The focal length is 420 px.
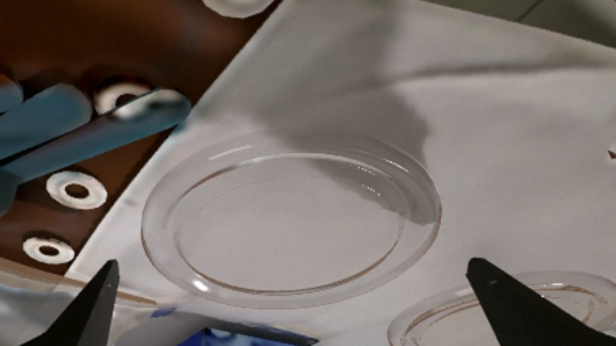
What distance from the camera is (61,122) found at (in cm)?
7.6

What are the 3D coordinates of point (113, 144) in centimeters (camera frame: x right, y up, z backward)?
(-4.2, 0.6, -8.5)

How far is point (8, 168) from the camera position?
85mm

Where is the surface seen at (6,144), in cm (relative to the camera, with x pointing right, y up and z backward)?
(-6.2, 0.6, -7.8)

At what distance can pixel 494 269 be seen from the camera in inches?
4.39

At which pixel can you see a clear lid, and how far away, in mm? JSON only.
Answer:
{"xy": [259, 238], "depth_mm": 116}

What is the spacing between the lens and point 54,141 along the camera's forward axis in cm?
8.2

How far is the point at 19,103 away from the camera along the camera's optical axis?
0.243 feet

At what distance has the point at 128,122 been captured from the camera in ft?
0.267

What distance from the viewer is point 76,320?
2.95 inches

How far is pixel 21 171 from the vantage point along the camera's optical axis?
87 millimetres
